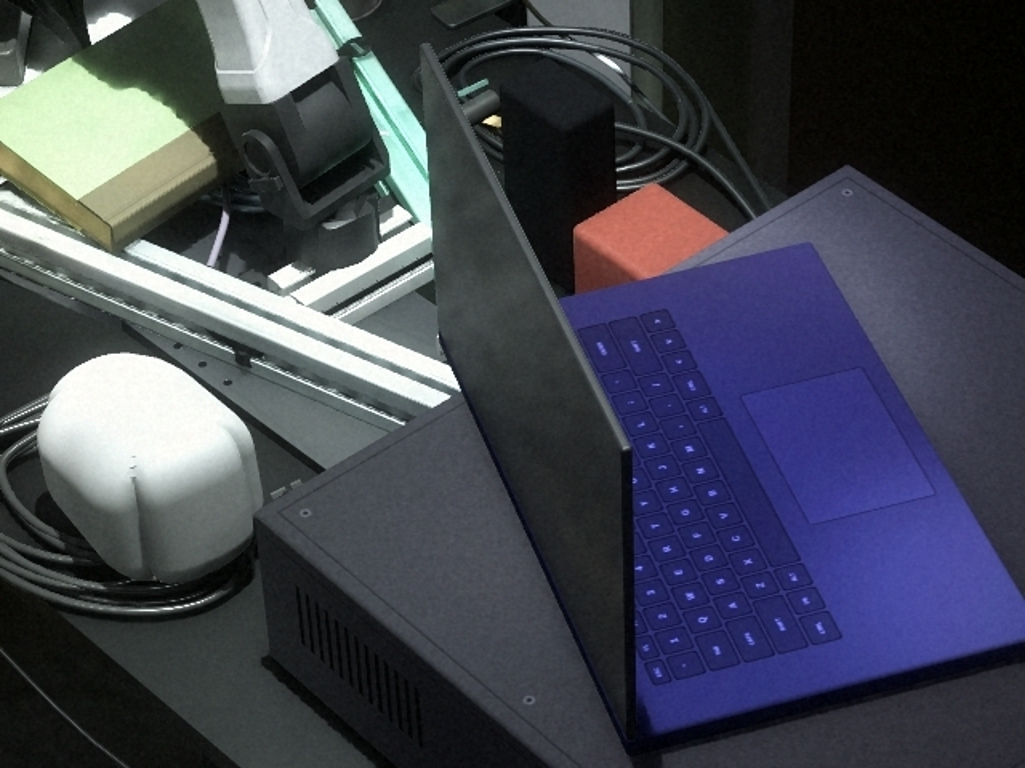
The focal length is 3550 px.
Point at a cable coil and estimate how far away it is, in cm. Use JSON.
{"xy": [522, 44], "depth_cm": 254.2}
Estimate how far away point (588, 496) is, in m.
1.826
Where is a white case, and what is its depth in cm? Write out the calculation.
Position in the image: (173, 468)
Edge pixels: (72, 370), (231, 561)
Size in pixels = √((231 - 72)² + (561 - 370)²) = 249 px
Actual size ≈ 15.8 cm
Depth = focal length · actual size / size in pixels = 3550 · 15.8 / 249 = 225.3 cm
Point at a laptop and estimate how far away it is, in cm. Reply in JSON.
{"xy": [644, 480], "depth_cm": 201.7}
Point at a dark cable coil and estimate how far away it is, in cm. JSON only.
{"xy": [56, 591], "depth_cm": 215.3}
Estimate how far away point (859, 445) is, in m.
2.033
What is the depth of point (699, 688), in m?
1.895
